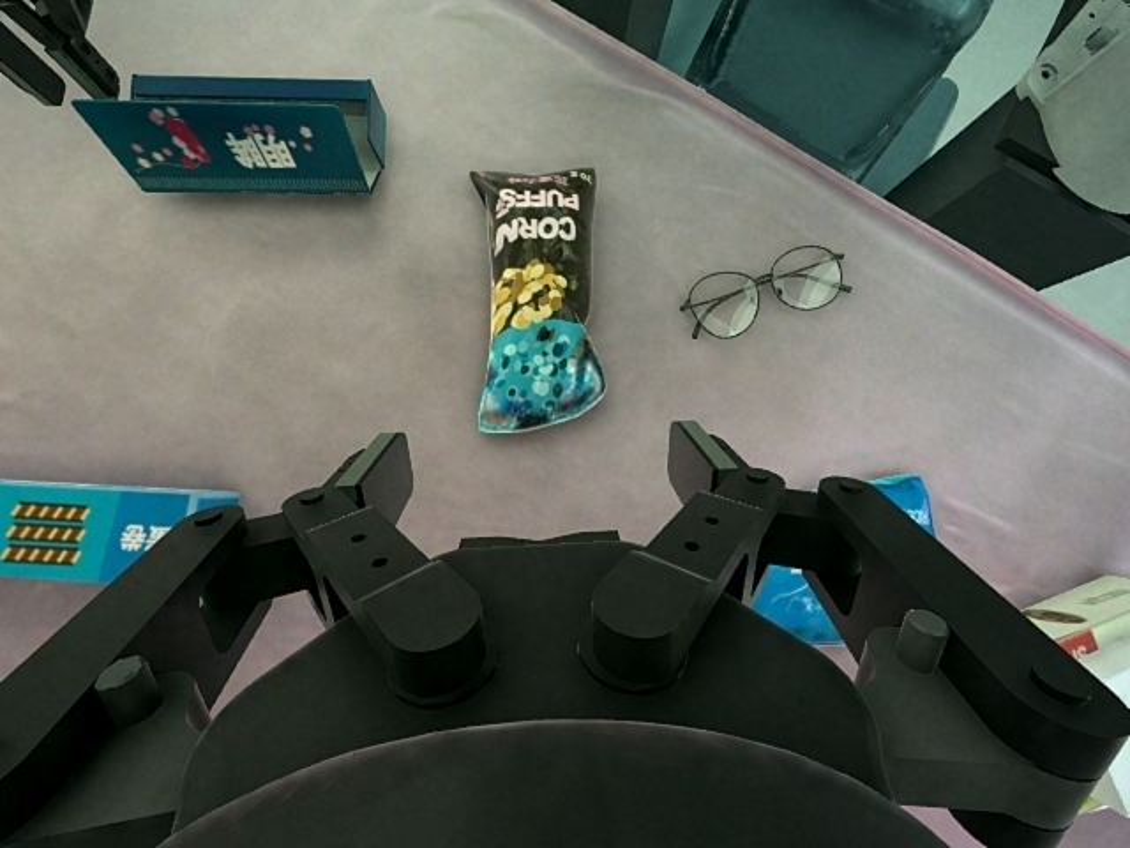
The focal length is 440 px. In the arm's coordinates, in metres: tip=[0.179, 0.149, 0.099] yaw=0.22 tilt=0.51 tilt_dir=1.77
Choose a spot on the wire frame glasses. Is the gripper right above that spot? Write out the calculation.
Wire frame glasses: at (807, 276)
Where the gripper would land: (541, 466)
Offset right in the image ≈ 0.209 m
Offset up in the image ≈ 0.137 m
Image right, in the arm's axes = (cos(yaw), sin(yaw)) = (cos(0.22), sin(0.22)) = (0.976, 0.218)
Image up, in the arm's axes = (-sin(yaw), cos(yaw)) = (-0.218, 0.976)
Move = offset right × image right + offset up × image up = 0.209 × (0.976, 0.218) + 0.137 × (-0.218, 0.976) = (0.174, 0.179) m
New position = tip + move = (0.179, 0.149) + (0.174, 0.179) = (0.353, 0.328) m
Distance to move = √(0.174² + 0.179²) = 0.250 m
Lined up (within 0.02 m)? 0.250 ≥ 0.02, so no
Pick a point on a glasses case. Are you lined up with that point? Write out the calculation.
Glasses case: at (241, 122)
Where the gripper would land: (541, 466)
Offset right in the image ≈ -0.180 m
Offset up in the image ≈ 0.218 m
Image right, in the arm's axes = (cos(yaw), sin(yaw)) = (cos(0.22), sin(0.22)) = (0.976, 0.218)
Image up, in the arm's axes = (-sin(yaw), cos(yaw)) = (-0.218, 0.976)
Move = offset right × image right + offset up × image up = -0.180 × (0.976, 0.218) + 0.218 × (-0.218, 0.976) = (-0.223, 0.174) m
New position = tip + move = (0.179, 0.149) + (-0.223, 0.174) = (-0.044, 0.323) m
Distance to move = √((-0.223)² + 0.174²) = 0.283 m
Lined up (within 0.02 m)? 0.283 ≥ 0.02, so no
